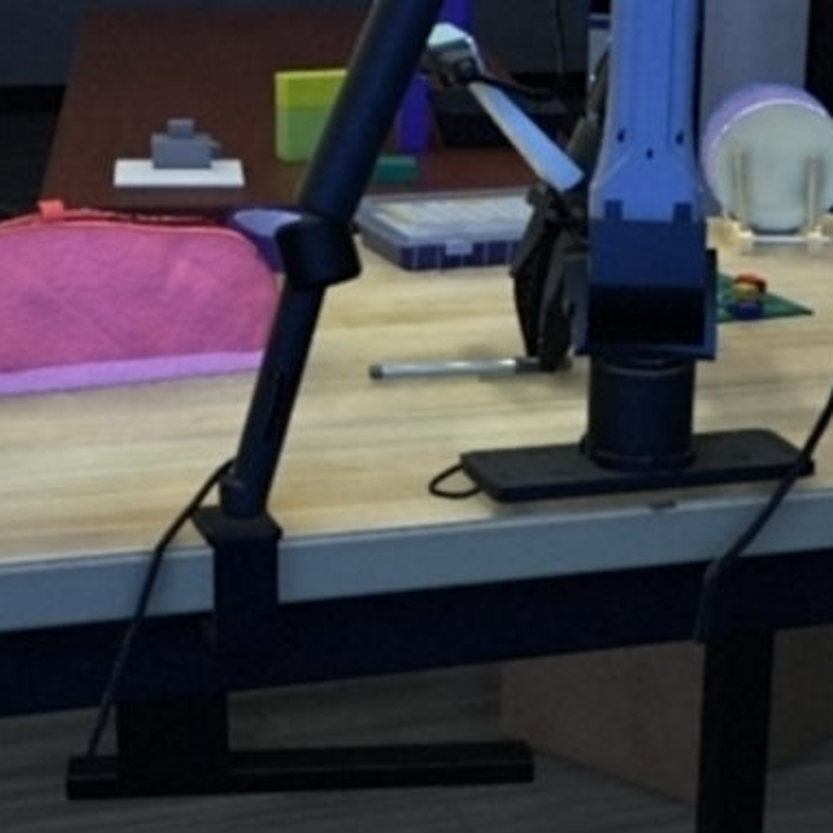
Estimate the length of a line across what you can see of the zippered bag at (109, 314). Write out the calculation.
Actual size ≈ 11.6 cm
Edges: (100, 211), (116, 384)
Size in the image = √((116 - 100)² + (384 - 211)²) = 174 px
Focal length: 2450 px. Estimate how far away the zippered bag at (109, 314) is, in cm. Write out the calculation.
Distance = focal length · actual size / size in the image = 2450 · 11.6 / 174 = 163.3 cm
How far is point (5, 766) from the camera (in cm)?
320.0
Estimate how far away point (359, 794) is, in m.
3.147
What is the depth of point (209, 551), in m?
1.325
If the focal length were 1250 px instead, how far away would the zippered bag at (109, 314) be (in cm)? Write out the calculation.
Distance = focal length · actual size / size in the image = 1250 · 11.6 / 174 = 83.3 cm
